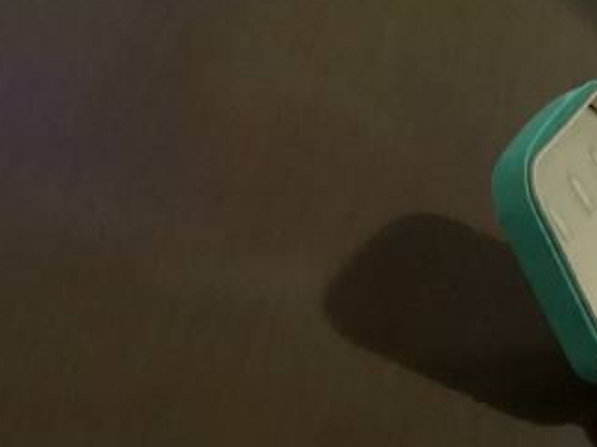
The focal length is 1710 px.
> How far back from the lens is point (305, 277) in cm? Answer in a sentence.
It's 68cm away.
> Give me the range from the camera to point (69, 80). In cm, please. Tell me briefly.
75cm from the camera.
> Estimate how far from the lens point (159, 423) is. In cm, please. Tell me briefly.
Looks like 60cm.
> Checking: how far is point (507, 109) from my camera right now in cm? Tell me briefly.
Approximately 81cm.
> Find the depth of point (104, 47). In cm, please. Tell me briefly.
78cm or so.
> Let me know the depth of point (191, 346). In cm, please. Answer in a sentence.
The depth is 64cm.
> Estimate the camera's range to point (148, 242). In cm, please. Answer in a sentence.
It's 68cm away.
